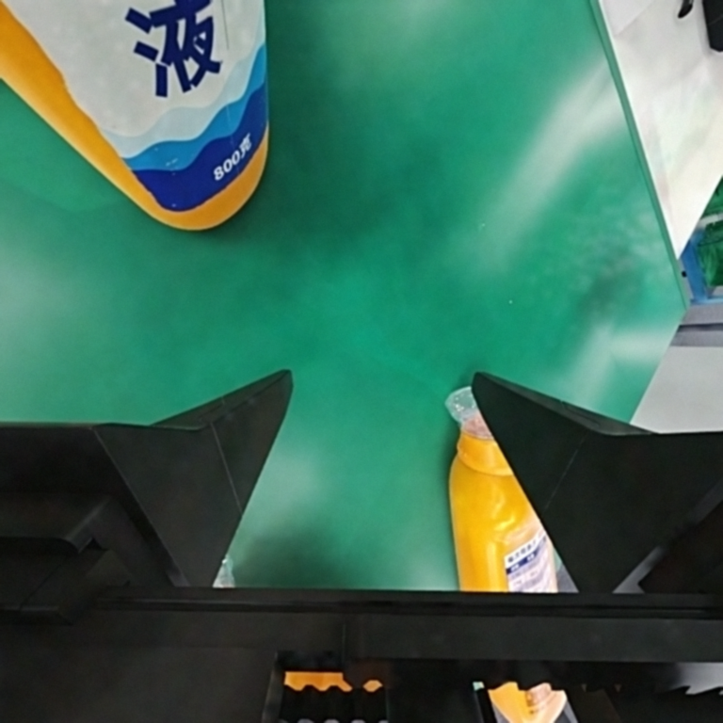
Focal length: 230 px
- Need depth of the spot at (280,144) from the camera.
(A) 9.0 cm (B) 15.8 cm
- (B) 15.8 cm
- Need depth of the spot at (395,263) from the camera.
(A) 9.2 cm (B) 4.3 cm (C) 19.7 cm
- (C) 19.7 cm
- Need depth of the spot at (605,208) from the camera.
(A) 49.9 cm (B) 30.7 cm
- (B) 30.7 cm
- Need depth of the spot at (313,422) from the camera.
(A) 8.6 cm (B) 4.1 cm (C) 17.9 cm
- (C) 17.9 cm
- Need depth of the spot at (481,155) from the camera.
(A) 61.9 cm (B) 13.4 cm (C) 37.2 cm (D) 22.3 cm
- (D) 22.3 cm
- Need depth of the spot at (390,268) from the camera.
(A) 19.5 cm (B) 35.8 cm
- (A) 19.5 cm
